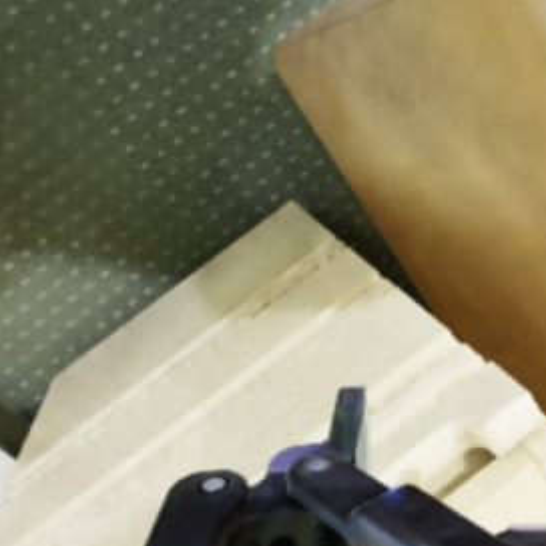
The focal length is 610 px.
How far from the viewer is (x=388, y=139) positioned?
20.48 inches

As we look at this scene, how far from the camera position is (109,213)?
2.953 feet

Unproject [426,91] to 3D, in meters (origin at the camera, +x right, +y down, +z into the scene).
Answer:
(0.095, -0.106, 0.379)

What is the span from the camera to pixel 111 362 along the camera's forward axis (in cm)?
73.8

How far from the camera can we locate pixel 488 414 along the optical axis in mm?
244

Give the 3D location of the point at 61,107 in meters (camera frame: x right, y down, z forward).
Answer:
(-0.238, -0.187, 0.867)

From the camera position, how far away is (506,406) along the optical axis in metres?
0.24

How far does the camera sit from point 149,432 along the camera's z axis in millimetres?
487

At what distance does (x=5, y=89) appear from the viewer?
85.7 centimetres

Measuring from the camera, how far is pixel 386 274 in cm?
96.6

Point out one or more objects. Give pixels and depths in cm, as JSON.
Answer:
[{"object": "drawer", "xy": [167, 434], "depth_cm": 47.1}]
